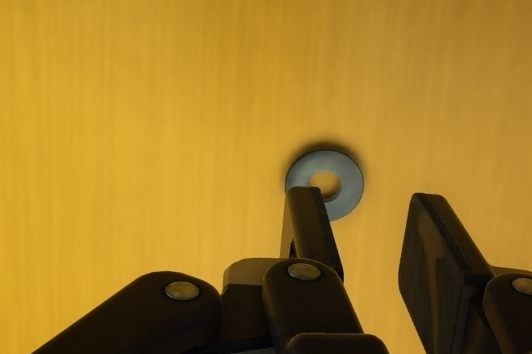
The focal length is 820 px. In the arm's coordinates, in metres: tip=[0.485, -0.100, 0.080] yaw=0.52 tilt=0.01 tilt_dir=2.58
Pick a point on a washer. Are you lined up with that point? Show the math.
Washer: at (350, 168)
Spot straight below the gripper: (333, 163)
Offset right in the picture ≈ 0.004 m
Offset up in the picture ≈ -0.001 m
Picture right, in the arm's axes = (cos(yaw), sin(yaw)) = (cos(0.52), sin(0.52)) = (0.868, 0.497)
Picture up, in the arm's axes = (-sin(yaw), cos(yaw)) = (-0.497, 0.868)
Move = offset right × picture right + offset up × picture up = 0.004 × (0.868, 0.497) + (-0.001) × (-0.497, 0.868) = (0.004, 0.001) m
New position = tip + move = (0.485, -0.100) + (0.004, 0.001) = (0.489, -0.099) m
Distance to move = √(0.004² + 0.001²) = 0.004 m
Lined up (within 0.02 m)? 0.004 < 0.02, so yes
